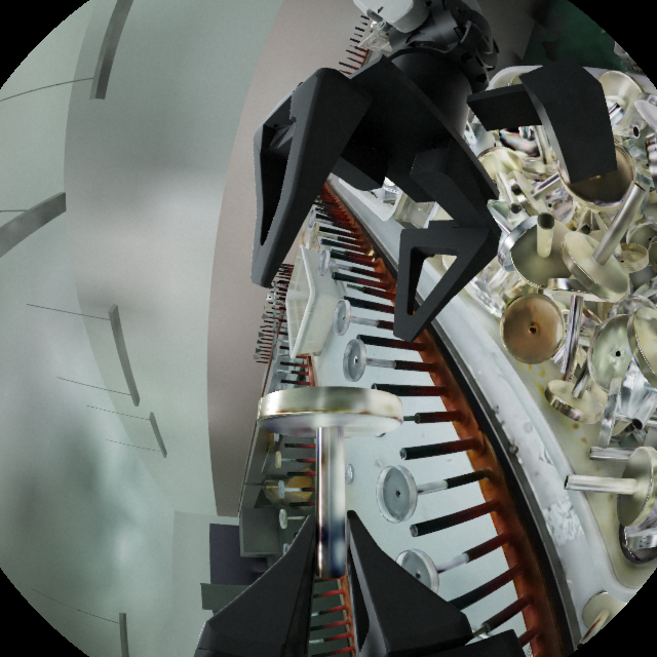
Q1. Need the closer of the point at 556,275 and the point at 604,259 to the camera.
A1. point at 604,259

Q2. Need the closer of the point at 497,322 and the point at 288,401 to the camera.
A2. point at 288,401

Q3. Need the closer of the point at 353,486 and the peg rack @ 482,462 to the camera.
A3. peg rack @ 482,462

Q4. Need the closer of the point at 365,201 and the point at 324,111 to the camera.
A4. point at 324,111

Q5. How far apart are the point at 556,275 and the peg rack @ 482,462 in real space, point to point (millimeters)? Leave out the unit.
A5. 274

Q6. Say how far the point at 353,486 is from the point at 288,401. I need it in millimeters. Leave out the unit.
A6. 773

